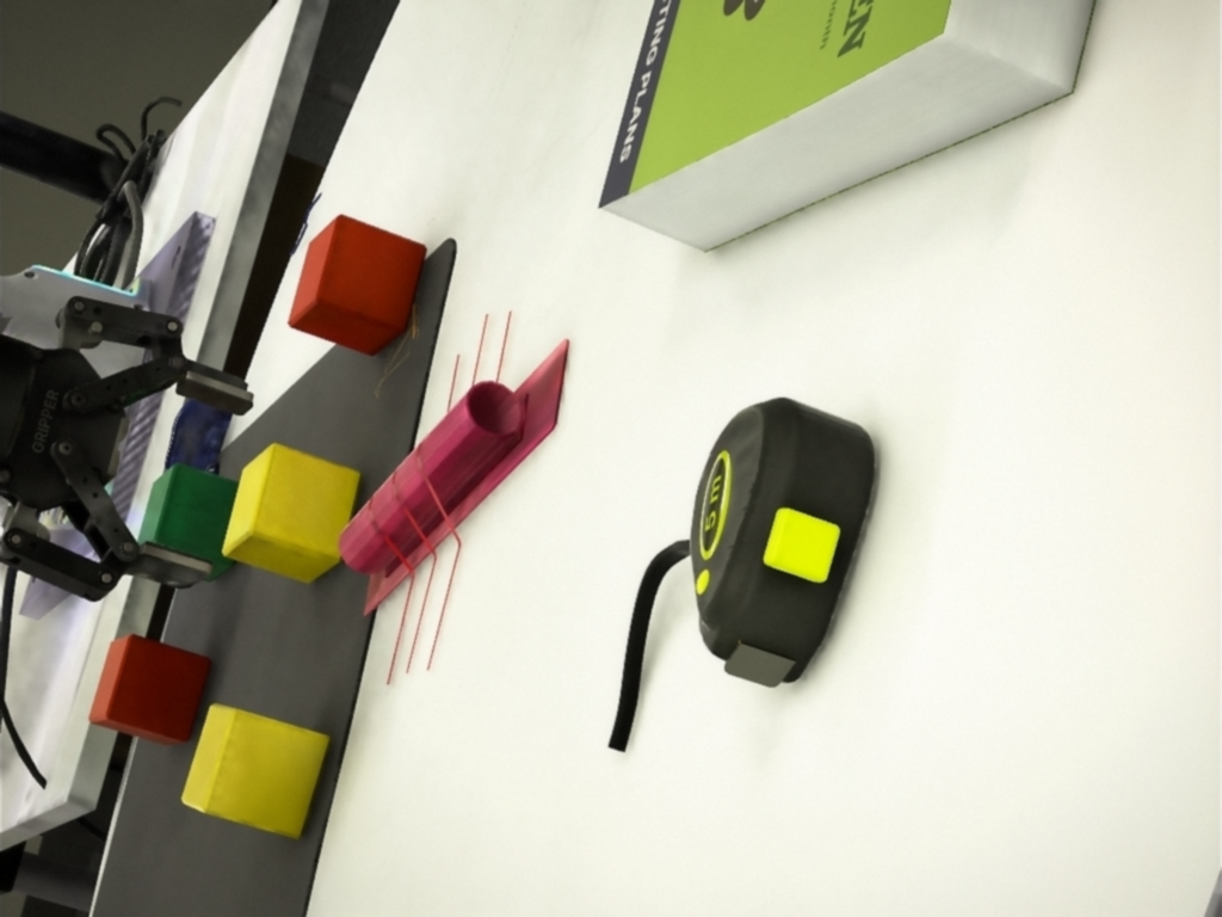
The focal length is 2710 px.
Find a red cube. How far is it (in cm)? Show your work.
Pixel: (374, 300)
Endpoints: (337, 343), (378, 228)
Span in the image = √((378 - 337)² + (343 - 228)²) = 122 px
Actual span ≈ 6.6 cm
Depth = focal length × actual span / span in the image = 2710 × 6.6 / 122 = 146.6 cm
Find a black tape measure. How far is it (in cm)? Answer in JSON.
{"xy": [755, 472], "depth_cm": 81.3}
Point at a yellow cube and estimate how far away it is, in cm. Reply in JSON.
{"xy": [272, 515], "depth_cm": 133.9}
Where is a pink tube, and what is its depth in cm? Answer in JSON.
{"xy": [440, 494], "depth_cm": 119.3}
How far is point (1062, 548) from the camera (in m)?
0.708
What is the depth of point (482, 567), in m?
1.151
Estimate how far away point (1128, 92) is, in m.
0.756
